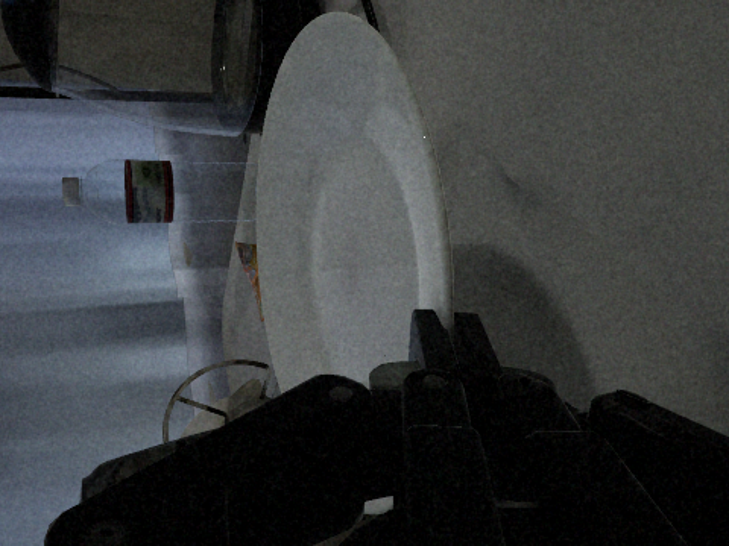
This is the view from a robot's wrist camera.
<question>Is the surface at column 122, row 505 less than 10 cm out from the lens? Write 1 for yes and 0 for no.</question>
<answer>1</answer>
<question>How far does the camera sit from the clear water bottle at column 233, row 187?</question>
<answer>Somewhere near 64.2 cm.</answer>
<question>I want to know how far the white plate at column 327, row 152 is from the camera.</question>
<answer>I'd say 25.0 cm.</answer>
<question>Camera distance of the surface at column 348, row 141?</question>
<answer>The surface at column 348, row 141 sits about 23.2 cm away.</answer>
